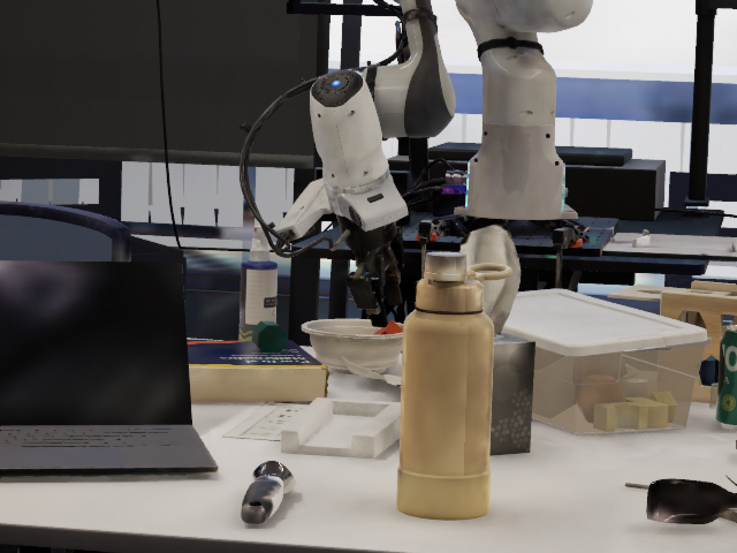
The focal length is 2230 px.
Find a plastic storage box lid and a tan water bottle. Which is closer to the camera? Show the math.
Plastic storage box lid: at (560, 309), depth: about 281.0 cm
Tan water bottle: at (433, 484), depth: about 218.3 cm
Compare the depths: 218.3 < 281.0
Answer: tan water bottle
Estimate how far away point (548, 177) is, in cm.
333.0
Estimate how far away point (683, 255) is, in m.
3.214
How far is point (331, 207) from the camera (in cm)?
293.1
